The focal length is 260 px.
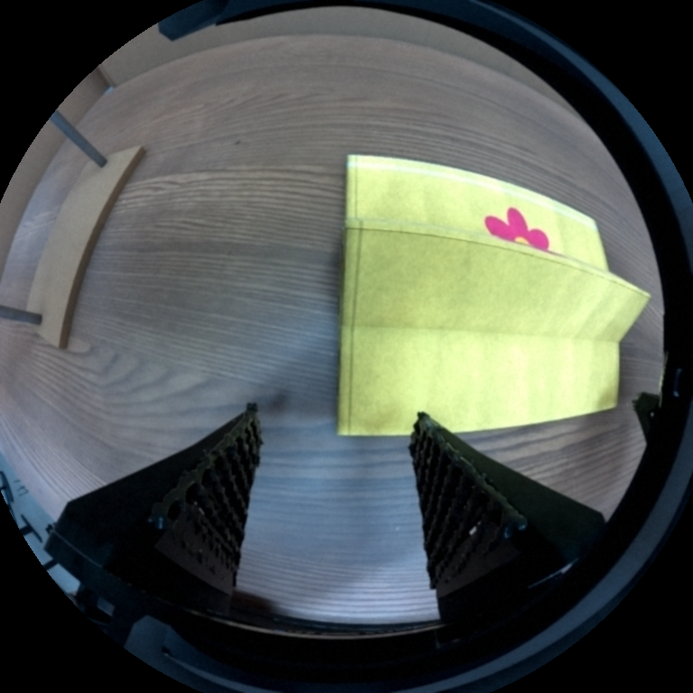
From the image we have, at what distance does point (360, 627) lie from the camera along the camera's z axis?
12.7 centimetres

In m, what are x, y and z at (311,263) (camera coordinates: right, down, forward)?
(-0.022, -0.051, 0.155)

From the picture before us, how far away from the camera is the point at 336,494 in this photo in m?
0.143

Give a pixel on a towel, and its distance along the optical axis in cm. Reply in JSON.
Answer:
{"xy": [475, 279], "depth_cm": 11.8}

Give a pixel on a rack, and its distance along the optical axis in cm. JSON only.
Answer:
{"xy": [105, 189], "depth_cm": 14.5}

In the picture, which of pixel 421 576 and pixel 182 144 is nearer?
pixel 421 576

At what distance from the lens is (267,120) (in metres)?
0.166

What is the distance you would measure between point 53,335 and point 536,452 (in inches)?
17.22

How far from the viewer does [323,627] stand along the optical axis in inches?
4.91

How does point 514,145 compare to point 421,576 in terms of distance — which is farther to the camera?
point 514,145

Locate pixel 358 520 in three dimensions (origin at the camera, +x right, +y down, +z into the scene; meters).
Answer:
(0.008, 0.113, 0.142)

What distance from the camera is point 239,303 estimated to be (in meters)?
0.151

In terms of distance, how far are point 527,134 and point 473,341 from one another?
284mm

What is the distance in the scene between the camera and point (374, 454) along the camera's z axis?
0.146 m

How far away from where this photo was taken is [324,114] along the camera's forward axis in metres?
0.168

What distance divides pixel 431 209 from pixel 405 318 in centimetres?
8.4

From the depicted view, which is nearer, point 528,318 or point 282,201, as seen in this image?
point 528,318

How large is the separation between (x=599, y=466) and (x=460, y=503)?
25.2 centimetres

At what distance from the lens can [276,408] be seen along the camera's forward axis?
147 mm
